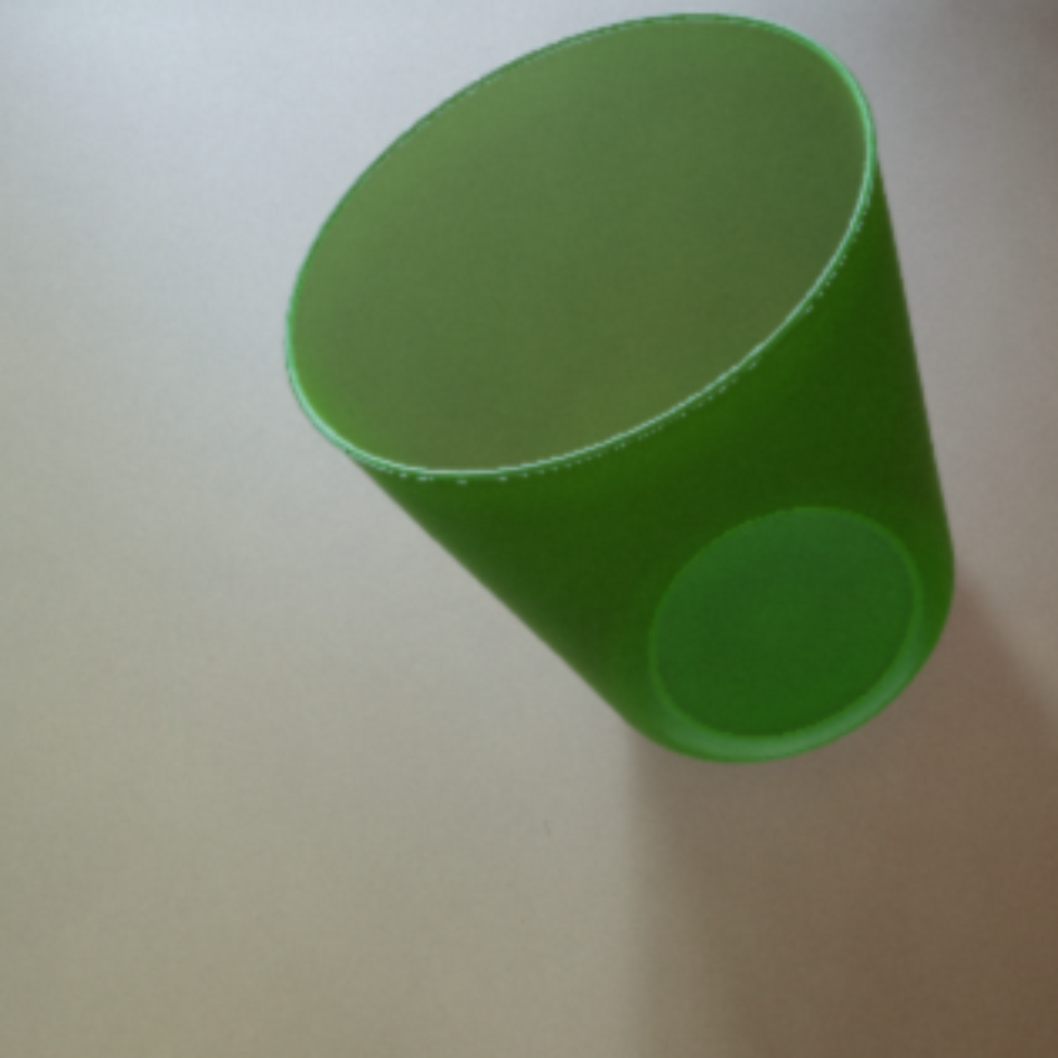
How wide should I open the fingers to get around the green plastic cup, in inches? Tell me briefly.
The real-world width of the green plastic cup is close to 2.7 inches.
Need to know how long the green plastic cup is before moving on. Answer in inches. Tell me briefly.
Measured along its longest side, the green plastic cup is about 3.9 inches.
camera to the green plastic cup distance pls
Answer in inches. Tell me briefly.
The green plastic cup appears at a camera distance of 11.3 inches.
